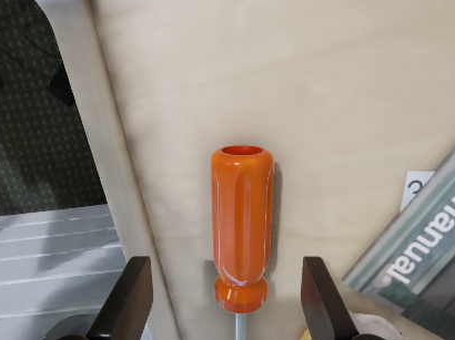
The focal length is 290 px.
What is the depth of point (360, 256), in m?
0.17
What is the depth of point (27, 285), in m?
0.44
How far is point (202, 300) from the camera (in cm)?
17.9
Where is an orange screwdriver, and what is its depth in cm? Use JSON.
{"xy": [243, 268], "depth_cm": 13.9}
